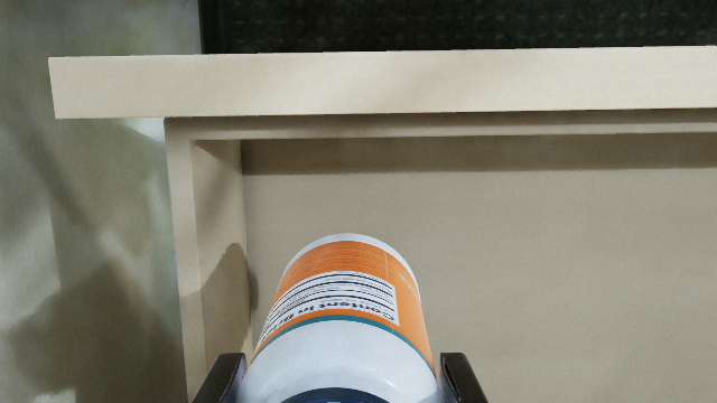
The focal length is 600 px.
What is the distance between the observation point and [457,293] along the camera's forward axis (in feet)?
1.030

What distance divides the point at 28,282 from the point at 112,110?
0.213m

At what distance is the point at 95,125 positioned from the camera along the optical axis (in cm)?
42.9

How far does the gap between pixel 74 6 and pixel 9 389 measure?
0.804 ft

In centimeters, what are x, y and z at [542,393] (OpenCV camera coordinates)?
(10.1, 10.6, 32.8)

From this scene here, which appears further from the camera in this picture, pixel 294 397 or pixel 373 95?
pixel 373 95

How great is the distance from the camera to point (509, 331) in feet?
1.048

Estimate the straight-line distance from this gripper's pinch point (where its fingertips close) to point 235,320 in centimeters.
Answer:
12.5

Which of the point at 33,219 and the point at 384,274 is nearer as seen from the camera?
the point at 384,274

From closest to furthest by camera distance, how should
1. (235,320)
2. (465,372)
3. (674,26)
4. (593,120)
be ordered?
(465,372)
(593,120)
(235,320)
(674,26)

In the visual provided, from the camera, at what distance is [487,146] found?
29.6 cm

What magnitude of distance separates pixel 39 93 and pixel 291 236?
0.184 metres

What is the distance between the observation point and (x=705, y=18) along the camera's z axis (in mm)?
799

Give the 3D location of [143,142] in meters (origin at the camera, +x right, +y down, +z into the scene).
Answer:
(-0.187, -0.051, 0.521)

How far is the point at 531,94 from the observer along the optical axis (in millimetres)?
179

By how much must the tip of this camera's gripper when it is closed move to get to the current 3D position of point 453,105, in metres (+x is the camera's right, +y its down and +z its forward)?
(0.033, -0.078, 0.017)

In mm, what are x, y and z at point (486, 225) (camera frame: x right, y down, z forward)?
(66, 12, 305)

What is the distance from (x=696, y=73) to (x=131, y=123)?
42.9 cm

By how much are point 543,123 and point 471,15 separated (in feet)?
2.106

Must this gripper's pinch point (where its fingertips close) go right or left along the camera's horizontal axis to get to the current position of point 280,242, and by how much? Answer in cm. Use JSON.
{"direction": "left", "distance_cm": 3.6}

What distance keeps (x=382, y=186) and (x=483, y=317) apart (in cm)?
9.0

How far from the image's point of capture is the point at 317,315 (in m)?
0.144

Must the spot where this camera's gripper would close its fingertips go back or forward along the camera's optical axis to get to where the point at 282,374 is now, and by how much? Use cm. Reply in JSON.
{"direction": "back", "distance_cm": 3.5}

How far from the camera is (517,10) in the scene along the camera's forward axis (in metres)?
0.797

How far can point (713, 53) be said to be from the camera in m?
0.177

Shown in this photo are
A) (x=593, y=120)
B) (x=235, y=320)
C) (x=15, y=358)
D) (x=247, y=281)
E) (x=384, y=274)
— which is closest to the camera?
(x=384, y=274)
